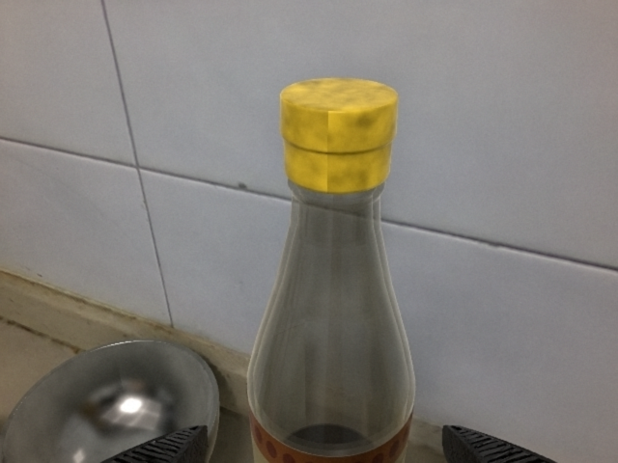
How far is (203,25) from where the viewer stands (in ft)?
0.67

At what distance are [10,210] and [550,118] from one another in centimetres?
35.0

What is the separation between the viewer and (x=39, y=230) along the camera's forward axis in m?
0.34

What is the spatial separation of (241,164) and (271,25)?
0.07m

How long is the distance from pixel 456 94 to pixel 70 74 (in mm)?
198

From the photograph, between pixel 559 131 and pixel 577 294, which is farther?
pixel 577 294

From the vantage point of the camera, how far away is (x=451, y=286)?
8.47 inches

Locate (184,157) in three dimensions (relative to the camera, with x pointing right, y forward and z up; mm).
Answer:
(-64, 245, 38)

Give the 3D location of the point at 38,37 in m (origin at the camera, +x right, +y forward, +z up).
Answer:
(-0.142, 0.246, 0.102)

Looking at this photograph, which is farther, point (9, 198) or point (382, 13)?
point (9, 198)

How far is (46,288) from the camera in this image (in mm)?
365

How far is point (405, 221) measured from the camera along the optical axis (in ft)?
0.68

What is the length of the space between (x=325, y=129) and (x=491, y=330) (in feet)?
0.50

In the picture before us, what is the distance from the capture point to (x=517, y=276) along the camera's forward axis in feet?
0.65

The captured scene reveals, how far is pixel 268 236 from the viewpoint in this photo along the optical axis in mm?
247

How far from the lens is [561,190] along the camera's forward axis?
0.17 meters

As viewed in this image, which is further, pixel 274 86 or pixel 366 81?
pixel 274 86
